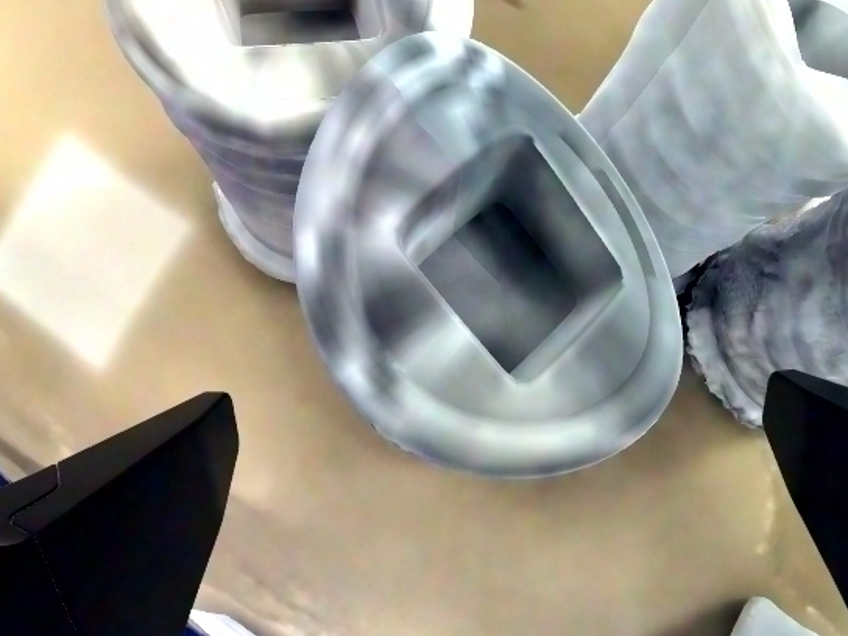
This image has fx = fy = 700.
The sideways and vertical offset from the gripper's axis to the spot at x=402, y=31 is 1.6 centimetres to the left and 5.9 centimetres up.
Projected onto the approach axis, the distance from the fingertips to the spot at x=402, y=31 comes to 1.7 centimetres.
